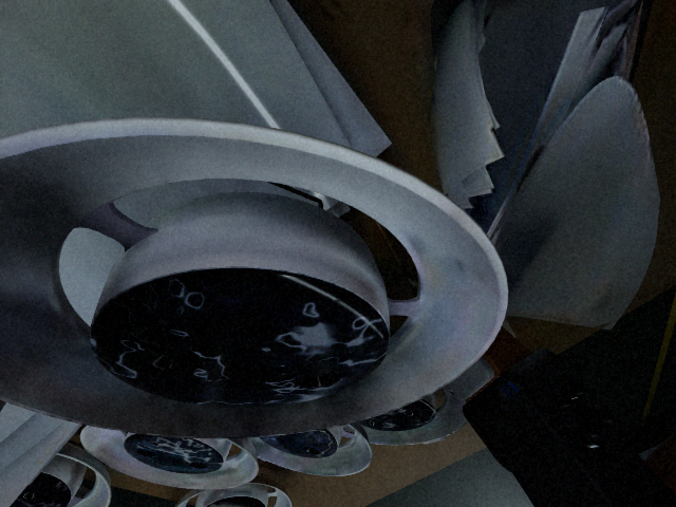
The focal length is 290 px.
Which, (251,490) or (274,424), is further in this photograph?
(251,490)

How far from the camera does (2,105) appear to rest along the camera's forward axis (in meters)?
0.129

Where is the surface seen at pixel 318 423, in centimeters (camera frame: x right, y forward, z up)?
(-0.9, 14.0, -8.1)

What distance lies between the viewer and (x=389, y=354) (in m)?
0.128

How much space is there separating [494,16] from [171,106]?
0.791ft

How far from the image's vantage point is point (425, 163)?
24.7 centimetres

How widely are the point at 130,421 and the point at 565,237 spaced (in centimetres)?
44.4

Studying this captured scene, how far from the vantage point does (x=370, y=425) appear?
1.022 ft

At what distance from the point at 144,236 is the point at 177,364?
3.8 centimetres

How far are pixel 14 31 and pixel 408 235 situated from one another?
17.6 cm

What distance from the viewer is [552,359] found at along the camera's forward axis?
0.317 feet

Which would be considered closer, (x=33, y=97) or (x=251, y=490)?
(x=33, y=97)

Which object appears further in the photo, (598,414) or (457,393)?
(457,393)

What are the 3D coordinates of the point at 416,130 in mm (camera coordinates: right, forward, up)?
(62, 231, 97)

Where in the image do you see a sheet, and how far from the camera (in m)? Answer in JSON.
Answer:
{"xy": [23, 470], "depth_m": 0.224}

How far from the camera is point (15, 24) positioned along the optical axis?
117mm

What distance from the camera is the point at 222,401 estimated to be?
0.104m

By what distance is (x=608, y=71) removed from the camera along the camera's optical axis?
0.257m
